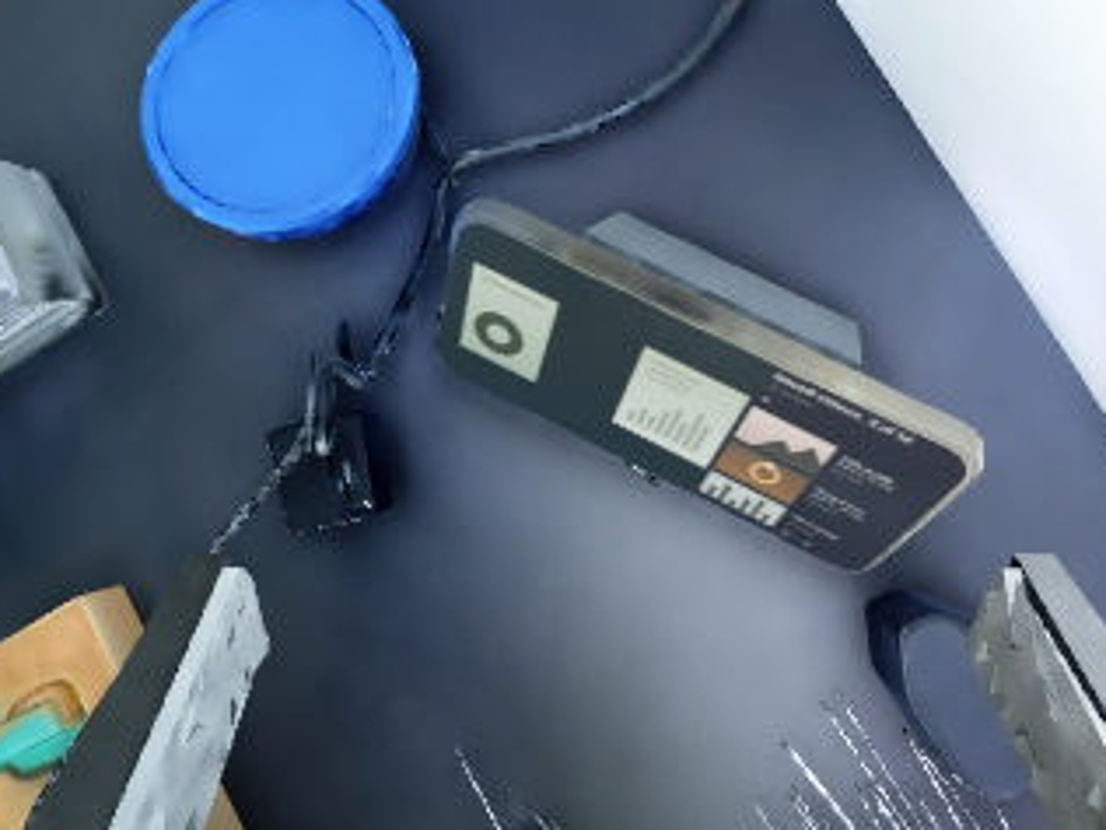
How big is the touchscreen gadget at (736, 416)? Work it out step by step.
Actual span: about 16.0 cm
Opposite edges: (445, 277), (937, 513)
Apparent span = sqrt((937 - 445)^2 + (513 - 277)^2) = 546 px
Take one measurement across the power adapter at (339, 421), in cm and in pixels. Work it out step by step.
Actual span: about 3.9 cm
Opposite edges: (266, 438), (380, 413)
Apparent span = sqrt((380 - 266)^2 + (438 - 413)^2) = 117 px
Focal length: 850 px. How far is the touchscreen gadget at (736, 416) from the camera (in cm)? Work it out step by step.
Depth = focal length * actual span / apparent span = 850 * 16.0 / 546 = 24.9 cm
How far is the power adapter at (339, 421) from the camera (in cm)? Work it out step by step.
Depth = focal length * actual span / apparent span = 850 * 3.9 / 117 = 28.3 cm
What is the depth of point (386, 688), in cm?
30.7
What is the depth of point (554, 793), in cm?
29.9
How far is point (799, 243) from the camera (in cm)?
30.4
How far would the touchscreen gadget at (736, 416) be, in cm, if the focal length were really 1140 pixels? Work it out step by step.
Depth = focal length * actual span / apparent span = 1140 * 16.0 / 546 = 33.4 cm
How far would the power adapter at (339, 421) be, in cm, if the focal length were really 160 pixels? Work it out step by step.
Depth = focal length * actual span / apparent span = 160 * 3.9 / 117 = 5.3 cm
